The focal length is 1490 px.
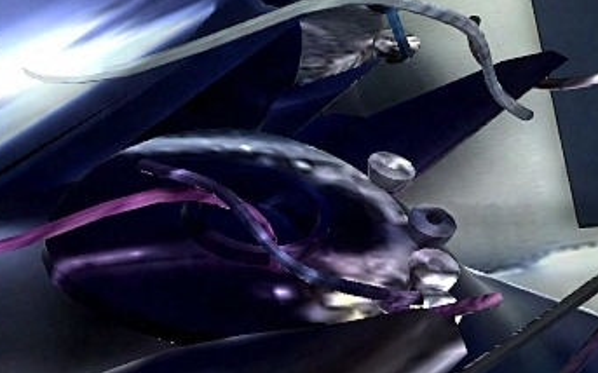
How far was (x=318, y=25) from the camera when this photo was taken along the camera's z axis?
1.375 feet

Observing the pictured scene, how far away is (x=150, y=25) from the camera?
0.321m

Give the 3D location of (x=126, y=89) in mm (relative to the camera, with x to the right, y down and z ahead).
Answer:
(-38, -21, 328)

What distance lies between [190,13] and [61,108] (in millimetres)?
36

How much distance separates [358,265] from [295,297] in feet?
0.060

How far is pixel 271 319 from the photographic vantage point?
291 mm

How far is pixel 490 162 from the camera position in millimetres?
464

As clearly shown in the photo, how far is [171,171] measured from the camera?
0.290 m

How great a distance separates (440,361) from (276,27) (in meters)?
0.096

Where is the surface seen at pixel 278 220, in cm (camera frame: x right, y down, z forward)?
(-0.5, 0.7, 32.3)

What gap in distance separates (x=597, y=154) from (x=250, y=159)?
0.165m

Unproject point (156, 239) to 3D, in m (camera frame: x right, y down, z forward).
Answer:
(-0.029, 0.011, 0.304)

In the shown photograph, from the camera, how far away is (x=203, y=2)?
32.0 cm

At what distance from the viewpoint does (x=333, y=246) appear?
12.27 inches

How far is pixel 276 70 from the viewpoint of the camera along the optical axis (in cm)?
37.1

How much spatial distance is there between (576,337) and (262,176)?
12.7 centimetres

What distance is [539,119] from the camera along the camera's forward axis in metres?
0.473
